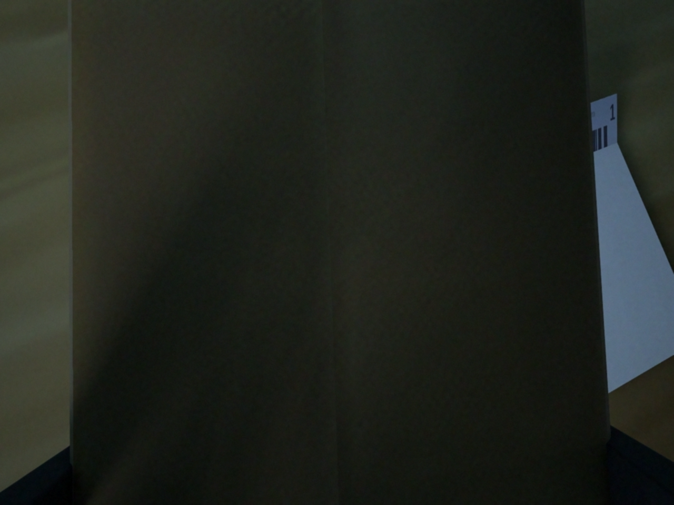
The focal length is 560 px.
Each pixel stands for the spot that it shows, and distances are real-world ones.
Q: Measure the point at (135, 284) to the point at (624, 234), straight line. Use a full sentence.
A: The direct distance between the point at (135, 284) and the point at (624, 234) works out to 26.1 cm.
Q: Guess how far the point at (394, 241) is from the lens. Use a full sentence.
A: The image puts the point at (394, 241) at a depth of 8.0 cm.
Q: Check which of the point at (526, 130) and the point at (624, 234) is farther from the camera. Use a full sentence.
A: Depth comparison of the point at (526, 130) and the point at (624, 234): the farther is the point at (624, 234).
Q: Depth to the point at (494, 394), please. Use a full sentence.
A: The estimated depth of the point at (494, 394) from the camera is 8.2 cm.
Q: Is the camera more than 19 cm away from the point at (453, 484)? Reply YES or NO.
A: NO
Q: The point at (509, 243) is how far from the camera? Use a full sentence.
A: In this image, the depth of the point at (509, 243) is roughly 8.5 cm.
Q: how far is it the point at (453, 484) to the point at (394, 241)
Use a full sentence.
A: The Euclidean distance from the point at (453, 484) to the point at (394, 241) measures 3.5 cm.
